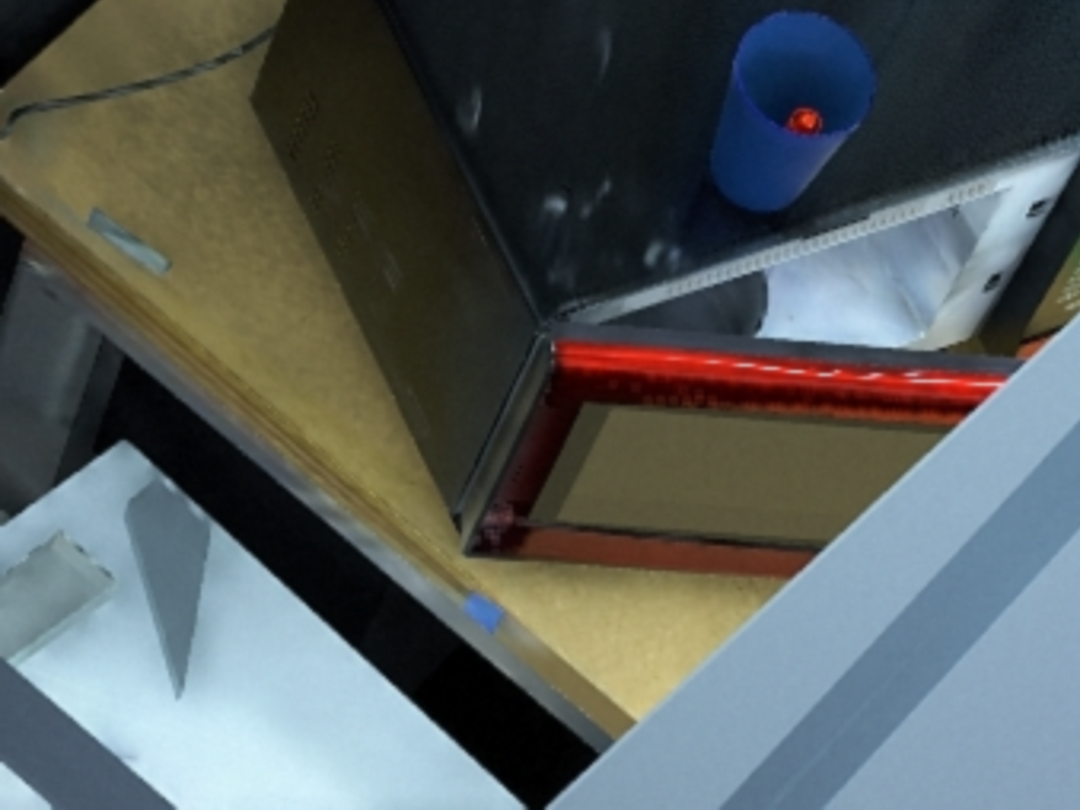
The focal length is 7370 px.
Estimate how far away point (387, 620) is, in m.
5.043
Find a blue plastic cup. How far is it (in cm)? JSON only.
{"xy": [769, 74], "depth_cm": 442.0}
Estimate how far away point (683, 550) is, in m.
4.578
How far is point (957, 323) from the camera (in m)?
4.711
